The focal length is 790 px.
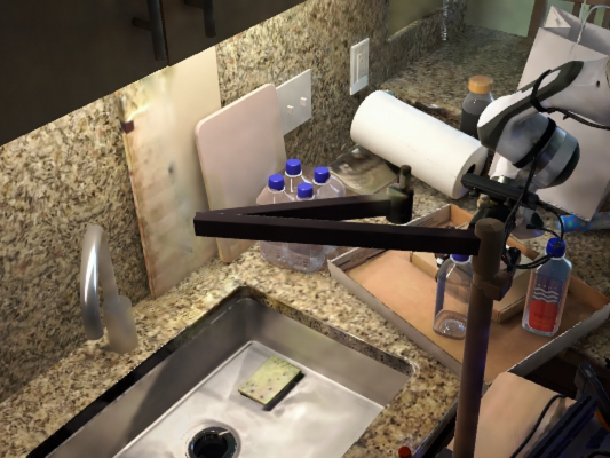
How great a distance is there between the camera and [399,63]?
198.1 centimetres

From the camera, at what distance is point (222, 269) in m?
1.541

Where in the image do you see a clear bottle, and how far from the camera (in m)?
[556, 269], 1.290 m

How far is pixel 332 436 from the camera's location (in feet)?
4.519

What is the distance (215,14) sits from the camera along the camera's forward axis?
945 millimetres

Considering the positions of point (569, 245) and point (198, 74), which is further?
point (569, 245)

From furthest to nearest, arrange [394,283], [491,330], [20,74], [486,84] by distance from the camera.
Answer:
[486,84]
[394,283]
[491,330]
[20,74]

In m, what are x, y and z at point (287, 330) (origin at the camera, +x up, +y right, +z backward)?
(-0.191, -0.032, -1.495)

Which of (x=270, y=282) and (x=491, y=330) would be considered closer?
(x=491, y=330)

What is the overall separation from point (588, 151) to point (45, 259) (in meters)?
1.010

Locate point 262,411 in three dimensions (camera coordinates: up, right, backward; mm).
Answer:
(-329, -76, -1428)

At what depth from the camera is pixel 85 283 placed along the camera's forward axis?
3.552 feet

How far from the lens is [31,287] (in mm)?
1240

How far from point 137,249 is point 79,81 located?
0.631 meters

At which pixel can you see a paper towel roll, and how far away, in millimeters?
(436, 151), 1659 millimeters

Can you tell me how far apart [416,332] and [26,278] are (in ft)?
2.081

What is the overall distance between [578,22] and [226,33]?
0.859m

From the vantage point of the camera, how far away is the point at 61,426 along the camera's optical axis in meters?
1.229

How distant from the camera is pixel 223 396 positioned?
4.788ft
